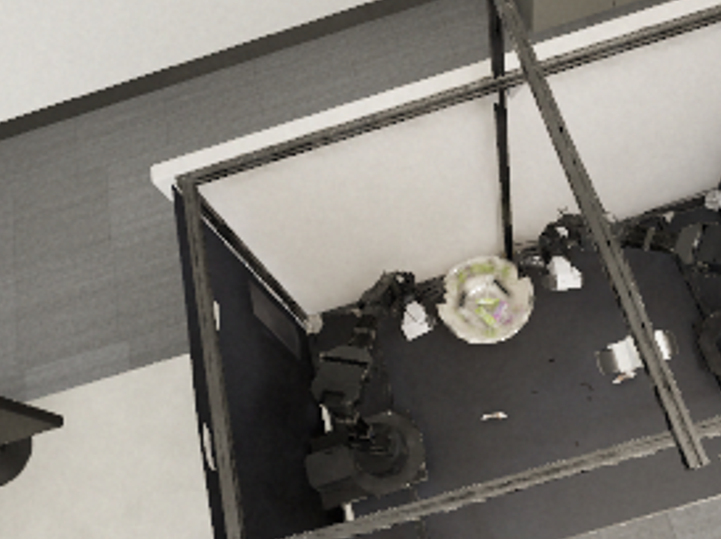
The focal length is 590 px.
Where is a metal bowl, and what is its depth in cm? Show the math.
Position in the image: (489, 278)
Endpoints: (485, 256), (485, 342)
Apparent size = 342 - 256 = 86 px
Actual size ~ 23.4 cm
Depth = focal length * actual size / apparent size = 590 * 23.4 / 86 = 160.5 cm
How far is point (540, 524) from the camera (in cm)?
141.7
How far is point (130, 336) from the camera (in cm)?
262.7
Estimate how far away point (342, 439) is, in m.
1.521
